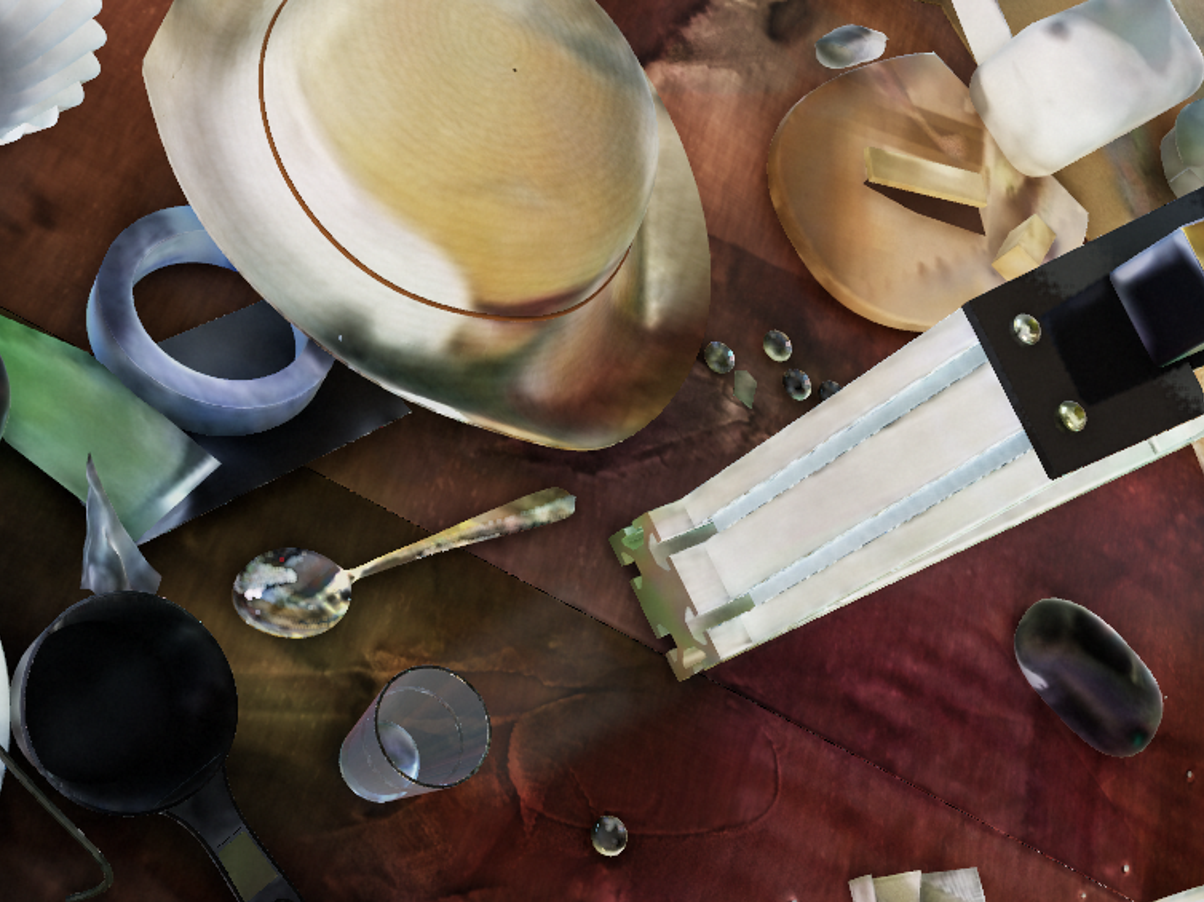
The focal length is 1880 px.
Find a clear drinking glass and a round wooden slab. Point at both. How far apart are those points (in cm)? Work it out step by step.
Clear drinking glass: at (428, 744), depth ~ 81.9 cm
Round wooden slab: at (915, 232), depth ~ 114.0 cm
Offset across the image ~ 35.2 cm
Depth offset = 114.0 - 81.9 = 32.1 cm
Distance = sqrt(offset across the image**2 + depth offset**2) = sqrt(35.2**2 + 32.1**2) = 47.6 cm
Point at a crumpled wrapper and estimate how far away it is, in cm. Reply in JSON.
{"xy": [112, 569], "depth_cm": 74.5}
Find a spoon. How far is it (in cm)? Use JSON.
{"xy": [270, 604], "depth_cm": 81.6}
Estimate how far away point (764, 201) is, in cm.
109.3
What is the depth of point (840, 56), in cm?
111.9
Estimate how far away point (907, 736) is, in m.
1.00
